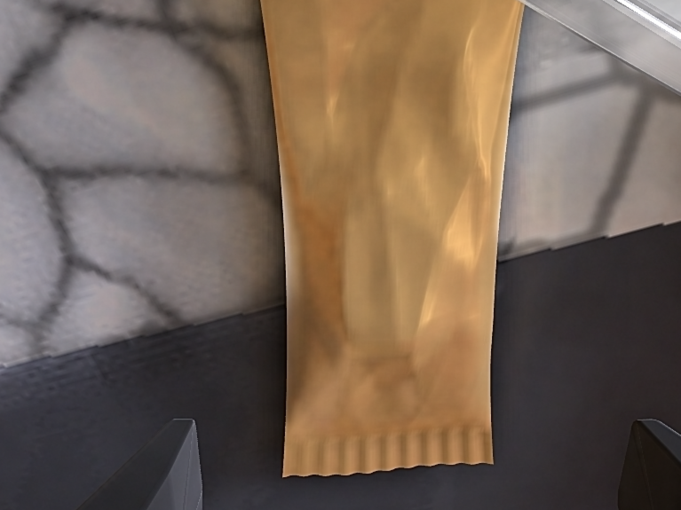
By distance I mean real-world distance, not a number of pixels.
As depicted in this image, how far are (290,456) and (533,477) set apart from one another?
0.043 m

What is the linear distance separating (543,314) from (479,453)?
26mm

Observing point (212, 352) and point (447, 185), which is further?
point (212, 352)

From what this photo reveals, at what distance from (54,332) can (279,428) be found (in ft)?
0.130

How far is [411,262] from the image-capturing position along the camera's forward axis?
0.397 ft

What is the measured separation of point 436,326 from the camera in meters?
0.125

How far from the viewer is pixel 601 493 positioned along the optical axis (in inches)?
6.32

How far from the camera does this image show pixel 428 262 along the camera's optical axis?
4.77 inches

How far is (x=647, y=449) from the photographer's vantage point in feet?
0.352

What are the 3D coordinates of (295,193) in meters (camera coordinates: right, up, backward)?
(-0.006, 0.008, -0.120)

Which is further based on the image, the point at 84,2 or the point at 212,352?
the point at 212,352

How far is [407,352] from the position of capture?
12.5cm

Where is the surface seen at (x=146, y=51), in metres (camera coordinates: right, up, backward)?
(-0.025, 0.027, -0.121)

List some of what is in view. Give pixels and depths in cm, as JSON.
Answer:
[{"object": "gold foil packet", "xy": [384, 274], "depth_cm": 12.1}]

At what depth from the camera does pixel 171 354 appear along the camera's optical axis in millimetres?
145

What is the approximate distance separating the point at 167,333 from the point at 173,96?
0.128 ft

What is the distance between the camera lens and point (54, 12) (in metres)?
0.118
